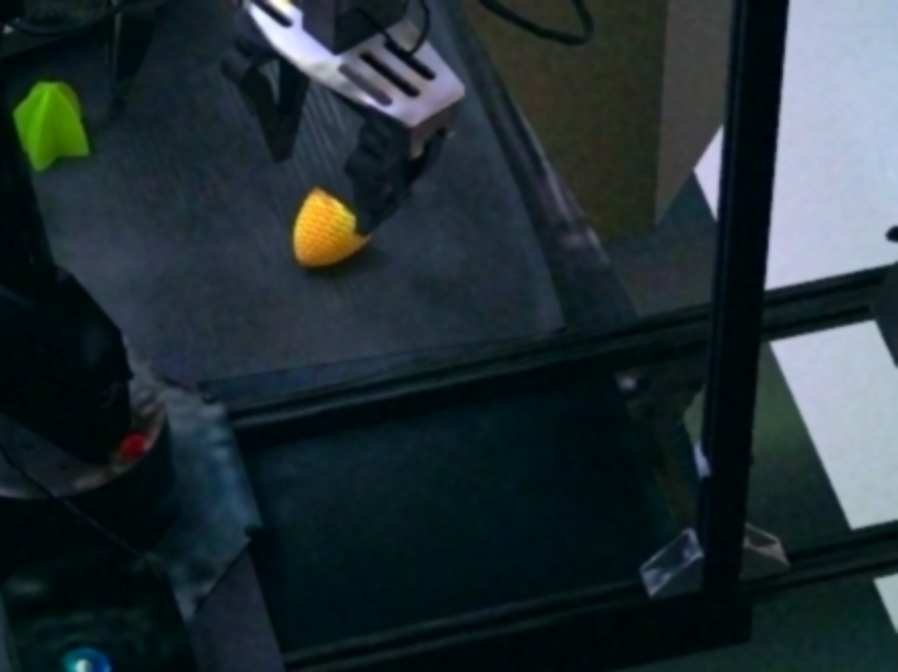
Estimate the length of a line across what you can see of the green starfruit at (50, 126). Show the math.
True size ≈ 4.2 cm
Edges: (38, 84), (59, 155)
Size in pixels = √((59 − 38)² + (155 − 84)²) = 74 px
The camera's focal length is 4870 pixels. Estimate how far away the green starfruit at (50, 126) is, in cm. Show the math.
Distance = focal length × true size / size in pixels = 4870 × 4.2 / 74 = 276.4 cm
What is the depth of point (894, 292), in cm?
256.4
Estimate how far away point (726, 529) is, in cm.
241.8
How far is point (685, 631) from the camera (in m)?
2.458
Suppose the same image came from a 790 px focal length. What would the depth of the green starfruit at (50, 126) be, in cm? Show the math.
Distance = focal length × true size / size in pixels = 790 × 4.2 / 74 = 44.8 cm
